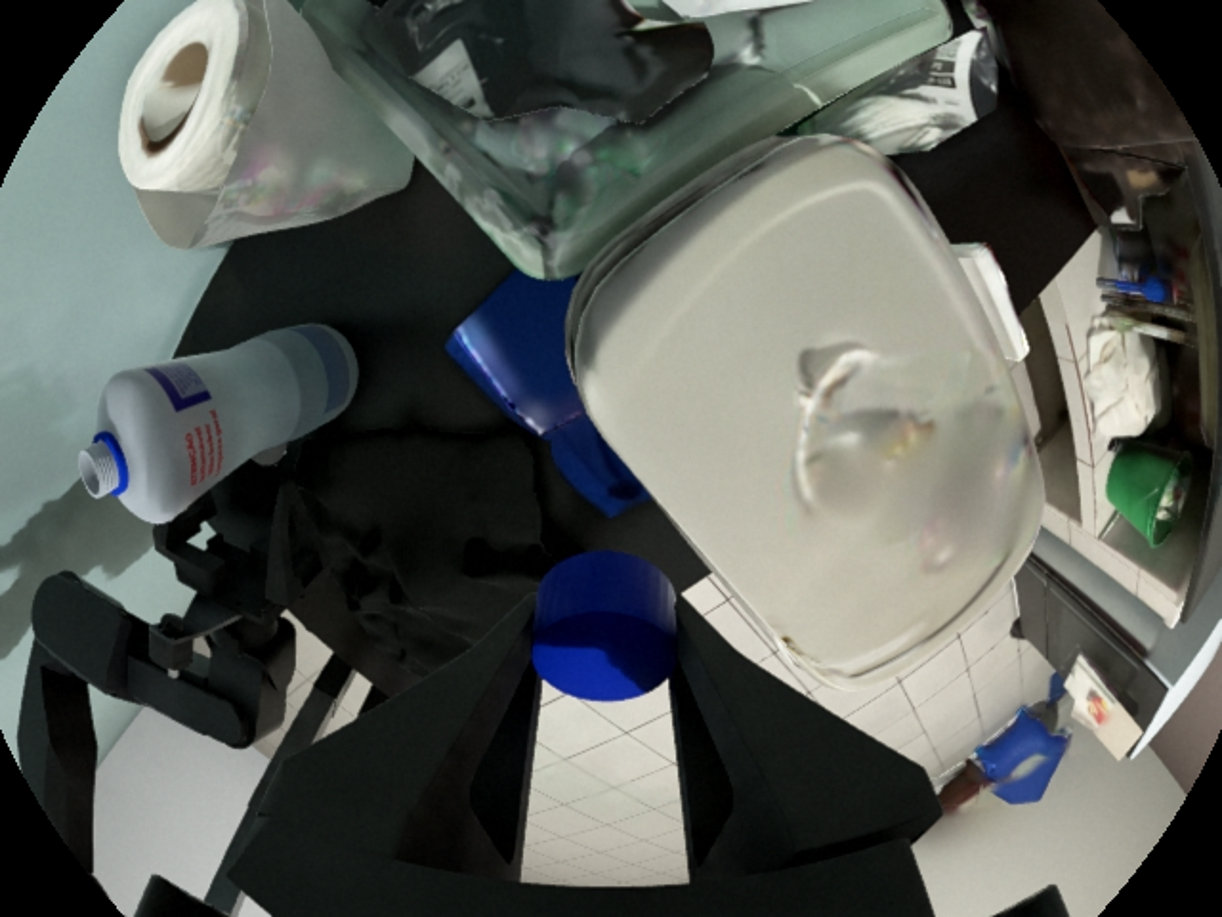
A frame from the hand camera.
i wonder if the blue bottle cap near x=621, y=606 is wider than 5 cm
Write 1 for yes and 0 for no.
0

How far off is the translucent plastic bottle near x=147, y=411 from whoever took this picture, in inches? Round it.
The translucent plastic bottle near x=147, y=411 sits about 5 in away.

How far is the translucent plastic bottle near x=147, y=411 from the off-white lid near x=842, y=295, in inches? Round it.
~12 in

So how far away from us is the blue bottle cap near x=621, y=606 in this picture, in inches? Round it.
3 in, roughly.

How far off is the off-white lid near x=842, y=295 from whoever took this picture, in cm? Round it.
It's about 13 cm away.

